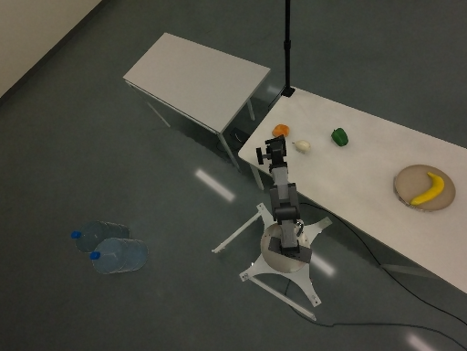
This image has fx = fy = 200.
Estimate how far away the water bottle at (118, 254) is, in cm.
168.8
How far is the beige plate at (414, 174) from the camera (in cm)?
94.5
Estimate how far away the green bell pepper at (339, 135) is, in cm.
104.2
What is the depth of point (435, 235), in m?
0.86
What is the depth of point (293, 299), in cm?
153.0
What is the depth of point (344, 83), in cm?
208.2
